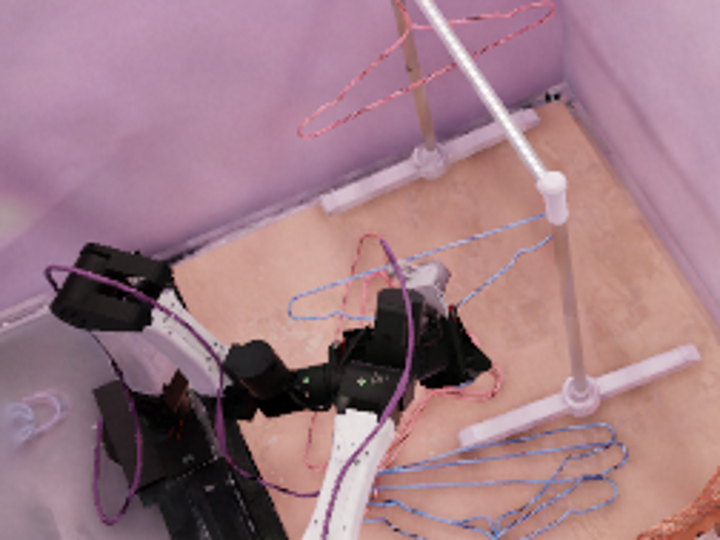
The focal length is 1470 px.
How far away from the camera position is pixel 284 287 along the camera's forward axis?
2.375 metres

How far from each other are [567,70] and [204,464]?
88.4 centimetres

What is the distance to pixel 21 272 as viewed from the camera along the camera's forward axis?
7.781 ft

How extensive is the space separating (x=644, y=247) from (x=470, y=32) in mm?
440

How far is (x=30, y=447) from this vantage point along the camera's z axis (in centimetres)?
229.4

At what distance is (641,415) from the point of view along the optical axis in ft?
7.143

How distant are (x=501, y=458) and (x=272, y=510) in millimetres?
332

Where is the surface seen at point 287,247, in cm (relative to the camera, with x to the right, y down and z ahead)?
(-11.2, -3.8, 241.1)

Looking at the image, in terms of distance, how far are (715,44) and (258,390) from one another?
0.741 meters

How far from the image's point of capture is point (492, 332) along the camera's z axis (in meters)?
2.282

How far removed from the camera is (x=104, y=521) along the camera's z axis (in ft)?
7.159

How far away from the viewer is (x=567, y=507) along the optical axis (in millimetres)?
2125

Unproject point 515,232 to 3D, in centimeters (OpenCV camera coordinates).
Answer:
(24.8, -5.9, 236.6)

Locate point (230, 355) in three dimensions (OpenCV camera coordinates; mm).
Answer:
(-163, 110, 1988)

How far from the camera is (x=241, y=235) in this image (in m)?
2.443

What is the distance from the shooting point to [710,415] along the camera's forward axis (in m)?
2.160

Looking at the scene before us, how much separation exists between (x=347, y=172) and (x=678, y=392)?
2.249ft
